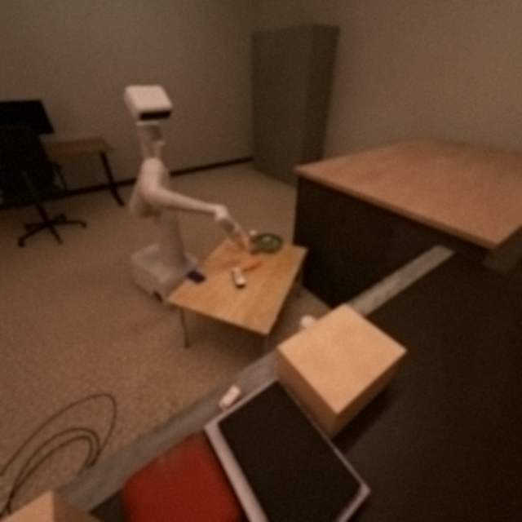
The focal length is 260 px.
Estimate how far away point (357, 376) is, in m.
0.535
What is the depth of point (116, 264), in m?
2.462
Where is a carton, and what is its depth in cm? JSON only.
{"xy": [310, 366], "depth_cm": 55.2}
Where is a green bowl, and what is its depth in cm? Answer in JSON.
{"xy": [274, 241], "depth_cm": 192.6}
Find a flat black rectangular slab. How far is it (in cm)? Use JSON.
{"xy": [274, 458], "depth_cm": 48.7}
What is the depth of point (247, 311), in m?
1.383
